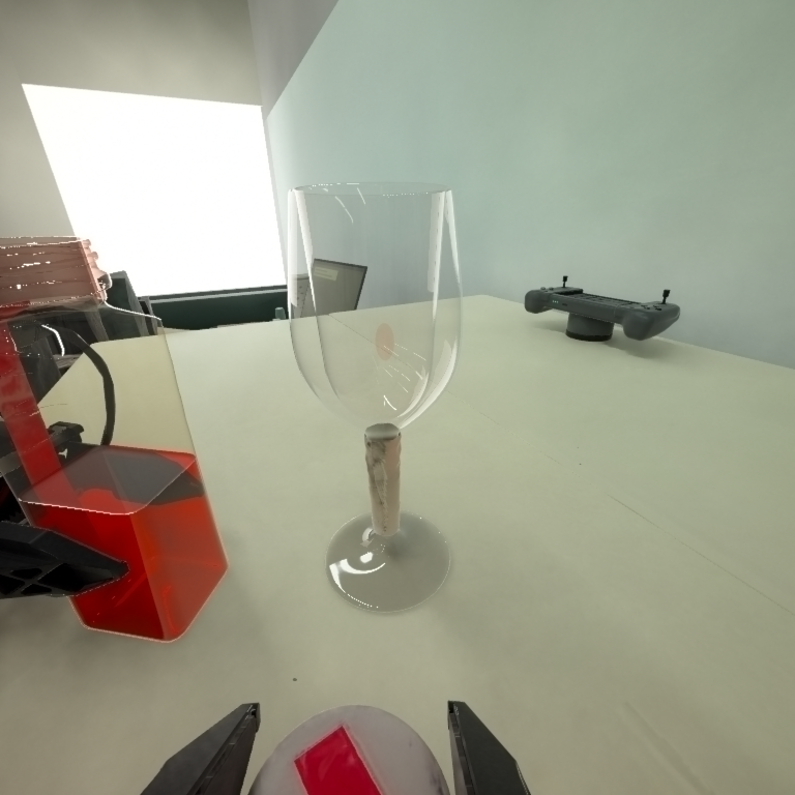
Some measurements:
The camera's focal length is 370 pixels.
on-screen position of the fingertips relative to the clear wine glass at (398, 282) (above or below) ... below
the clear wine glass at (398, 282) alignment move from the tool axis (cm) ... right 1; up 10
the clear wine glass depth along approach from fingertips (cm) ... 5
